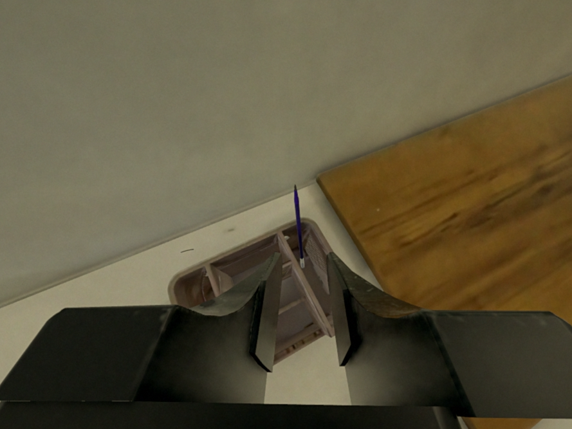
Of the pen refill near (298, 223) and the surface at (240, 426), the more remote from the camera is the pen refill near (298, 223).
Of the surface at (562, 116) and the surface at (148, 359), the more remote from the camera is the surface at (562, 116).
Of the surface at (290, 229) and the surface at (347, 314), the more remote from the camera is the surface at (290, 229).
